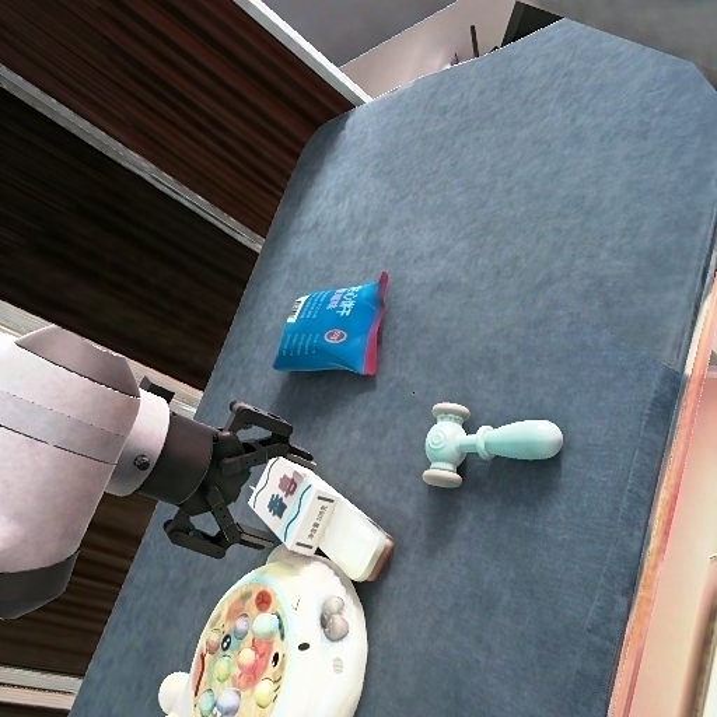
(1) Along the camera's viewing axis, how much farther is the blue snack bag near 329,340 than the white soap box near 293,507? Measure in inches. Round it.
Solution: approximately 4in
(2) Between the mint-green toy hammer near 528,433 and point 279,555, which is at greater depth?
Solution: point 279,555
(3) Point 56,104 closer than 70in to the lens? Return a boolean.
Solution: true
